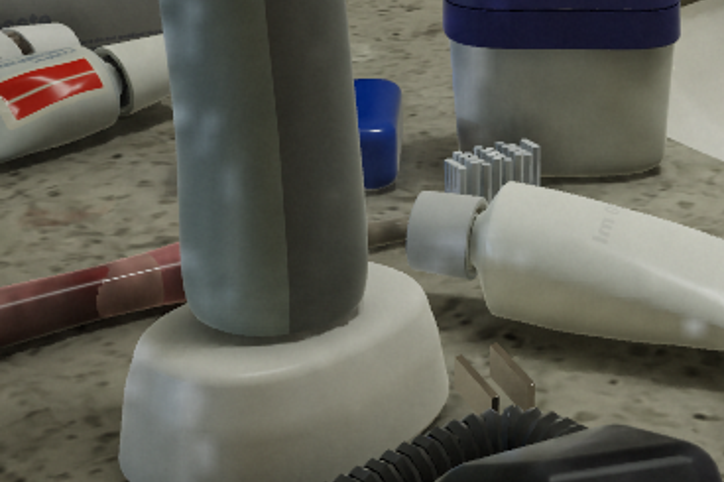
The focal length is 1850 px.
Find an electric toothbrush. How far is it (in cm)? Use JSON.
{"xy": [305, 201], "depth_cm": 31.0}
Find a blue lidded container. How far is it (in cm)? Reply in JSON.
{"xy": [528, 40], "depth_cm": 43.1}
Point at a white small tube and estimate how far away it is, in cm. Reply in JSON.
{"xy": [646, 272], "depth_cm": 35.6}
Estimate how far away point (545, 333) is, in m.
0.377
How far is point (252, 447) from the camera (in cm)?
30.9
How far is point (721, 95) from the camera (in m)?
0.704
